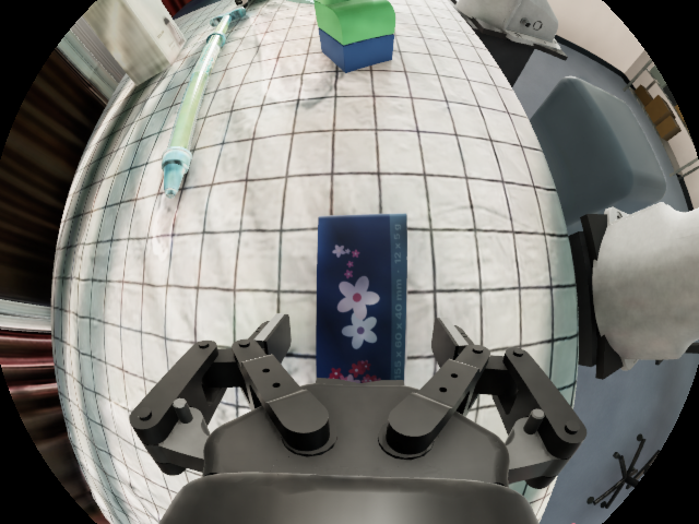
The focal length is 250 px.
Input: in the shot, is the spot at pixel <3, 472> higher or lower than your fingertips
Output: In the shot, the spot at pixel <3, 472> appears lower than the fingertips.
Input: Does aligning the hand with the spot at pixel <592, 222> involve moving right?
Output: Yep
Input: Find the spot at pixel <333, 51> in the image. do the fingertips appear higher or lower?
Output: The fingertips are lower in the image.
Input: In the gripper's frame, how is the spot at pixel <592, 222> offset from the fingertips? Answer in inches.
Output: In the end effector's frame, the offset from the fingertips to the spot at pixel <592, 222> is 9.4in right, 3.0in up and 1.9in forward.
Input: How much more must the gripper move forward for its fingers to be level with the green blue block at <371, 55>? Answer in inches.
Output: For the fingertips to be even with the green blue block at <371, 55>, the arm must advance 4.2in.
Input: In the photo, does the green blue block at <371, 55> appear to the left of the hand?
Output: Nope
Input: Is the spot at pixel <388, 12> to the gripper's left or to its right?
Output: Relative to the end effector, the spot at pixel <388, 12> falls on the right.
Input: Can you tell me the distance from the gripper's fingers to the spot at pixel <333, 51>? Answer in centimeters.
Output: The spot at pixel <333, 51> sits 27.7cm from the gripper's fingertips.
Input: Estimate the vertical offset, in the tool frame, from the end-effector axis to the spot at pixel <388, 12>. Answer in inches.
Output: The up/down move of the end effector in its own frame that lines it up with the spot at pixel <388, 12> is 11.0in up.
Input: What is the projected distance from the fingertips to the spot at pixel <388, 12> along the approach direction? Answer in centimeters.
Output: Depth-wise, along the approach, the spot at pixel <388, 12> lies in front of the fingers by 6.3cm.
